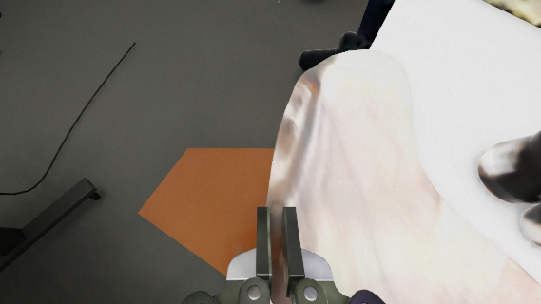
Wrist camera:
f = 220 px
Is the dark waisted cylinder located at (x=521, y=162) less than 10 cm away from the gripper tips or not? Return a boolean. False
